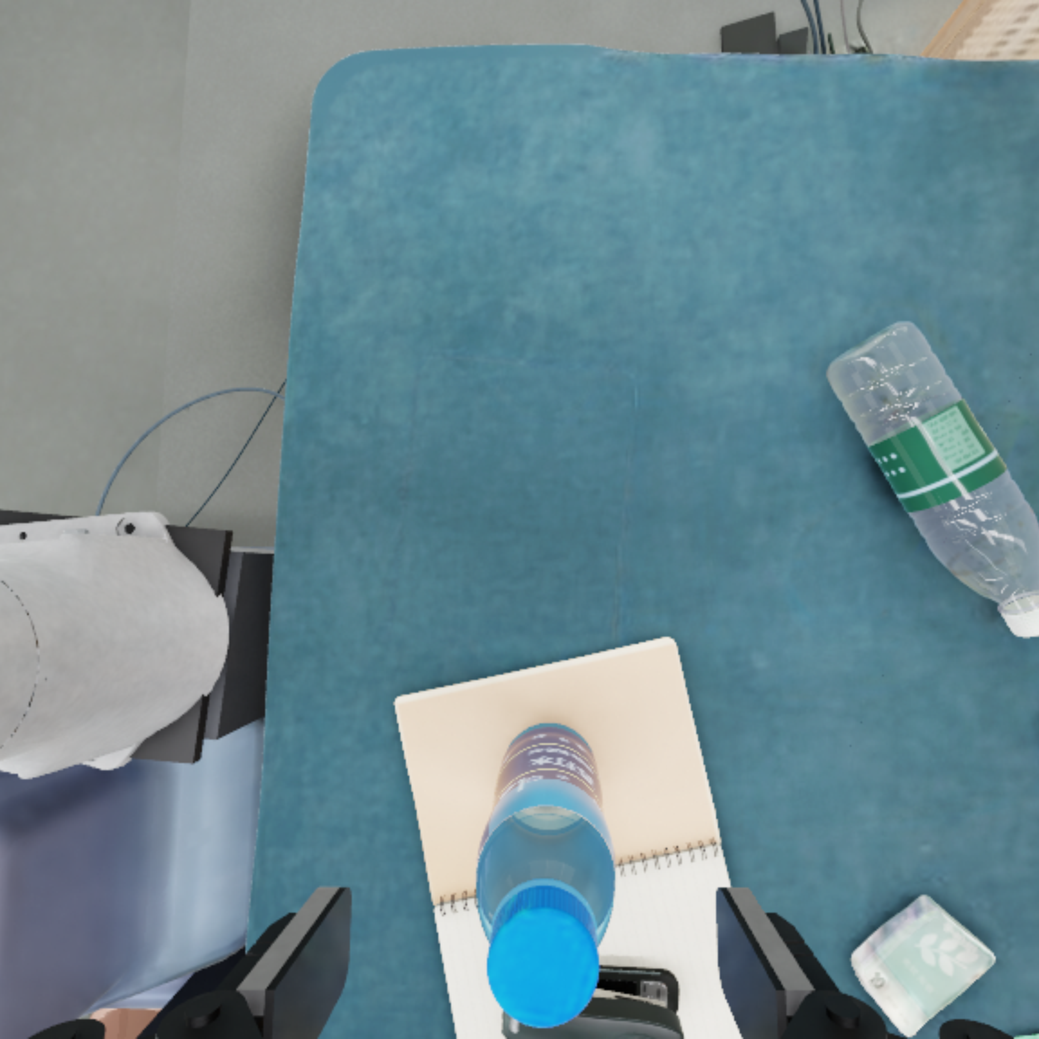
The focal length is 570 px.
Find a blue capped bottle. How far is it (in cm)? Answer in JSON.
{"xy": [552, 812], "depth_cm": 26.6}
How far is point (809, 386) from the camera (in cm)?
44.4
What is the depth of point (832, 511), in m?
0.436
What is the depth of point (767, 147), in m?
0.462
